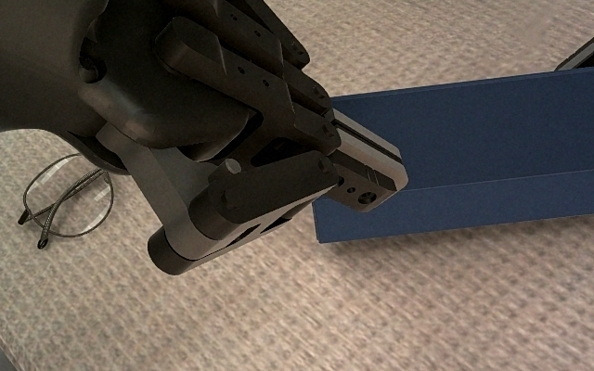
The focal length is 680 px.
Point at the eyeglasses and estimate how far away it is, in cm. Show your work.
Location: (57, 203)
Edge pixels: (41, 171), (90, 231)
Size in pixels = √((90 − 41)² + (231 − 171)²) = 77 px
True size ≈ 4.7 cm
Distance from the camera = focal length × true size ÷ size in pixels = 680 × 4.7 ÷ 77 = 41.5 cm
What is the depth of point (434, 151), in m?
0.310
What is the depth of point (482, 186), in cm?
32.6
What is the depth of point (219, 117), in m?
0.176
